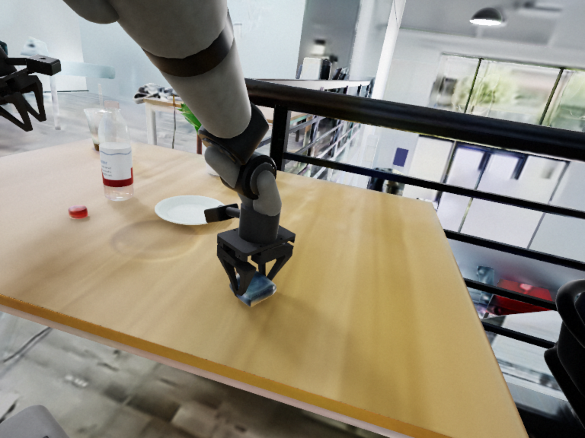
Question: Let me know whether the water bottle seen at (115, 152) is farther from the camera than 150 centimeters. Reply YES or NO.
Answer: NO

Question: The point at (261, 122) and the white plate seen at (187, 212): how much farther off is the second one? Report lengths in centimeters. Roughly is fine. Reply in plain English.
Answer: 38 centimeters more distance.

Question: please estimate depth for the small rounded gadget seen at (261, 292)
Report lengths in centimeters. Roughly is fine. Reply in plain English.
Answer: 49 centimeters.

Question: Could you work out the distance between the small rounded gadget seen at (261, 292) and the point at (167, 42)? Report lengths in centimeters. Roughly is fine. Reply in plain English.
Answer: approx 37 centimeters

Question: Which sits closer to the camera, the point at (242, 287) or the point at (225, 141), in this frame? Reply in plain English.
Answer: That's the point at (225, 141).

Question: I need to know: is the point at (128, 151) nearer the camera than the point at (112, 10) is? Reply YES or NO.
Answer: NO

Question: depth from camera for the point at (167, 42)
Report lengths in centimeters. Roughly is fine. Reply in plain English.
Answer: The point at (167, 42) sits about 19 centimeters away.

